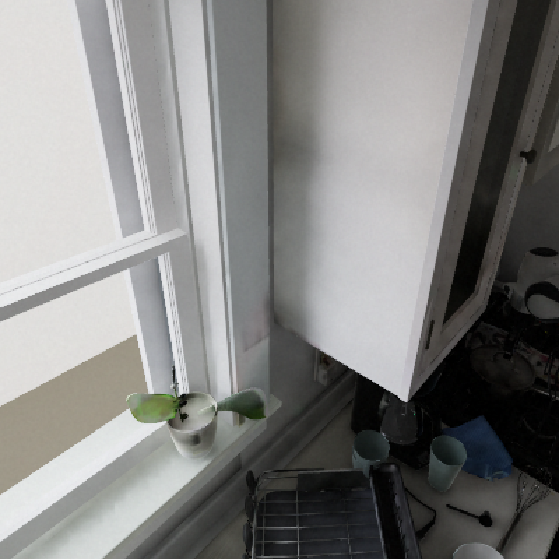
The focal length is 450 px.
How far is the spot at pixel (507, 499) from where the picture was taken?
112.5 cm
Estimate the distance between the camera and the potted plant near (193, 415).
92.4 cm
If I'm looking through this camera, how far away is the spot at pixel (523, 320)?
118.4 cm
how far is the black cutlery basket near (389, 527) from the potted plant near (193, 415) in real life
52.2 cm
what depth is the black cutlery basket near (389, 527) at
102.9 cm
